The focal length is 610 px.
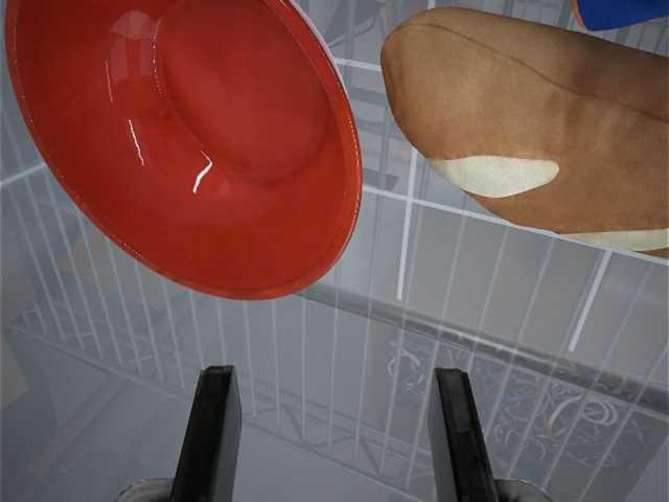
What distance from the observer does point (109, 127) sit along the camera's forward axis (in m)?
0.291

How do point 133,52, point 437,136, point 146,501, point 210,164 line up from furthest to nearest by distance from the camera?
point 210,164 > point 133,52 > point 437,136 > point 146,501

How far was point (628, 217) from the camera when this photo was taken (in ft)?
0.590

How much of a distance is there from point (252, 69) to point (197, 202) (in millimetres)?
74

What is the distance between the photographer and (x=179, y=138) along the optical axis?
30.4 centimetres

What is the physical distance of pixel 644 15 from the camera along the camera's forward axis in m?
0.127

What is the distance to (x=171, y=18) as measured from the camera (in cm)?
26.8

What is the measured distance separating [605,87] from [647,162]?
25mm

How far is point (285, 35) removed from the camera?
250mm

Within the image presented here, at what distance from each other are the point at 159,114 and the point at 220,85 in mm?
39

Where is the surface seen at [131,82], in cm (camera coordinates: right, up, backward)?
(-9.5, 7.9, -28.7)

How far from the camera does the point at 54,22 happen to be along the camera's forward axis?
0.249 m

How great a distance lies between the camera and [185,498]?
4.27 inches

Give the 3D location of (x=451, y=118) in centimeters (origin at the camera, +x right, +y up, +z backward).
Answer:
(3.5, 4.0, -18.7)

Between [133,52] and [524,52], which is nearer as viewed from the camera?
[524,52]

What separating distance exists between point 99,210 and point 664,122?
0.236 metres

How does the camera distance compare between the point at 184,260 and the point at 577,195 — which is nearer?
the point at 577,195

